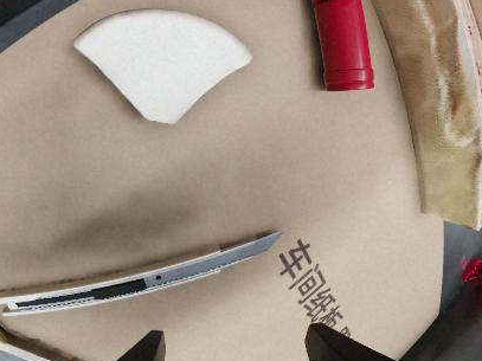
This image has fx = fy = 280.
Q: How much should the claw move across and up or down to aim at the white fan shaped block? [centimetres] Roughly is fine.
A: left by 3 cm, up by 9 cm
Q: From fingertips to the craft knife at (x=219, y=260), what's the distance? [centimetres] Roughly is fine.
A: 6 cm
Q: What's the remaining forward stroke to the white fan shaped block? [centimetres] Roughly is fine.
A: 4 cm
Q: How far is the surface at (x=379, y=270) from me, looking through this camera? [centimetres] Roughly is fine.
A: 18 cm
Q: The surface at (x=379, y=270), left or right of the fingertips, and how much? [centimetres] Roughly is fine.
A: right by 13 cm
